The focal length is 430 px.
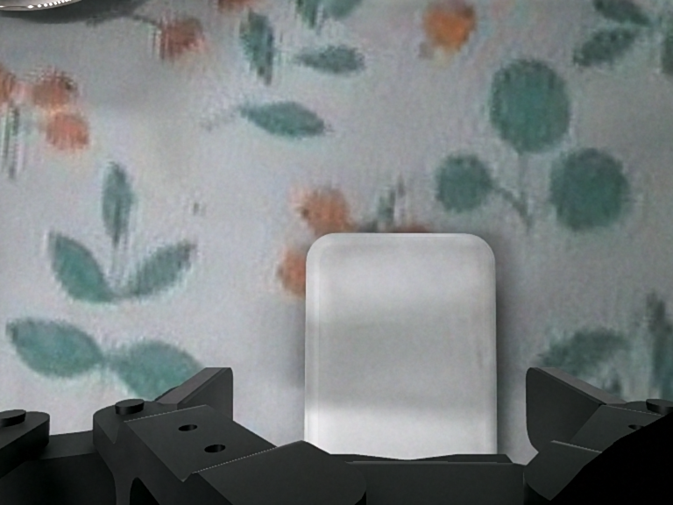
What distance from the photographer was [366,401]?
139 millimetres

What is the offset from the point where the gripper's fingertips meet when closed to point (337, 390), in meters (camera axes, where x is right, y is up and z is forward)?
(-0.012, -0.001, 0.008)

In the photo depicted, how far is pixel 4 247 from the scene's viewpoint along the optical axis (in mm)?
172

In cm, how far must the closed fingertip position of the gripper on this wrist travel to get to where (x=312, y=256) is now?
4.8

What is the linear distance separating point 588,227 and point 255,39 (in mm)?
146

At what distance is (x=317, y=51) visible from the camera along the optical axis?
16.9 cm

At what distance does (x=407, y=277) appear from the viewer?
0.460ft

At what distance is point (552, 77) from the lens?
0.538 ft

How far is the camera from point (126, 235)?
0.557ft

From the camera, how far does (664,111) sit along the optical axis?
16.1 centimetres

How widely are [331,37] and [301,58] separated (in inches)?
0.56

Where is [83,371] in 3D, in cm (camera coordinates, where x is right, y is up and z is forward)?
(-9.6, -4.5, 16.8)

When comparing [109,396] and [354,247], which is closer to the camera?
[354,247]

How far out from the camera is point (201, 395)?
3.94 inches

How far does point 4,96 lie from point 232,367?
0.452ft

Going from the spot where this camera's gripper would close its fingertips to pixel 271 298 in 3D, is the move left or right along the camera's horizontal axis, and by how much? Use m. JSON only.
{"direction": "left", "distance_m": 0.037}

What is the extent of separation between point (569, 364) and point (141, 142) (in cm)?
18.2

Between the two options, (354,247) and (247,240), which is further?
(247,240)

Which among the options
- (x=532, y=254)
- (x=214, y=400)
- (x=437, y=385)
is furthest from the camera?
(x=532, y=254)

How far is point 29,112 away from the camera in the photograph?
0.567ft

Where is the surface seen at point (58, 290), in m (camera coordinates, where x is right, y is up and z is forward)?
(-0.107, -0.015, 0.170)

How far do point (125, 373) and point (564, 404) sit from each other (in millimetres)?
150

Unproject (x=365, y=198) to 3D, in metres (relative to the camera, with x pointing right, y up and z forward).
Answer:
(0.011, 0.021, 0.166)

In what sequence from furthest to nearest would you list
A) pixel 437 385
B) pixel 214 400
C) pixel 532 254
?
pixel 532 254 > pixel 437 385 > pixel 214 400

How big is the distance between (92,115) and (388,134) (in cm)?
11.5

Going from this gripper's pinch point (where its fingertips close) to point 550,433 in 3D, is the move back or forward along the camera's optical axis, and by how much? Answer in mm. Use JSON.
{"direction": "back", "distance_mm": 22}

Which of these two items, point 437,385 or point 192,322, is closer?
point 437,385
